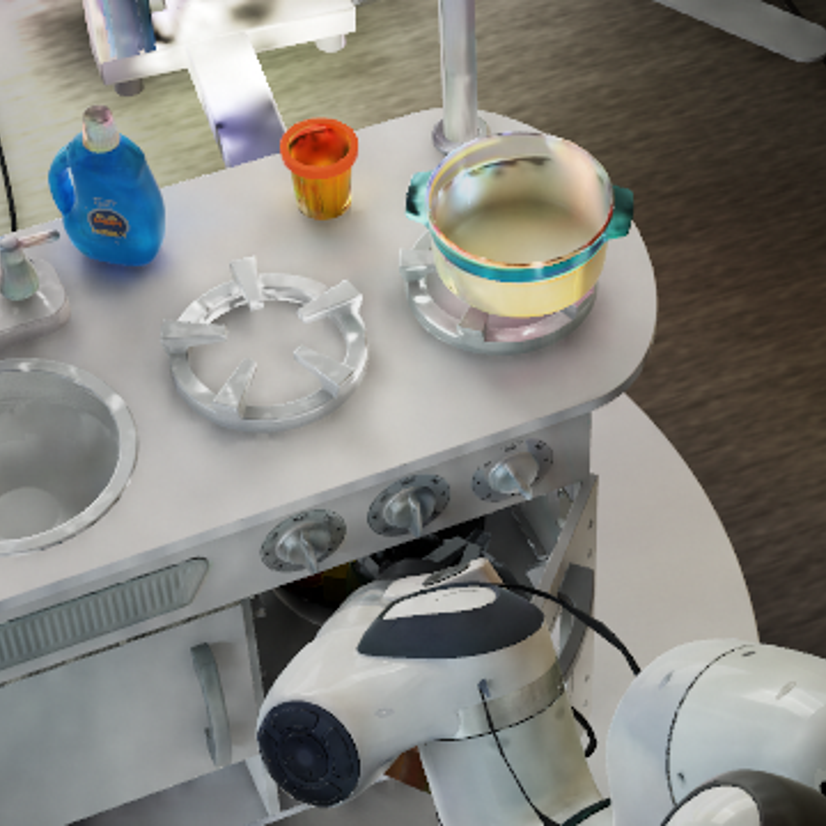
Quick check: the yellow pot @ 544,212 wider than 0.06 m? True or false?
True.
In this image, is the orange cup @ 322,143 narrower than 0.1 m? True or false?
True.
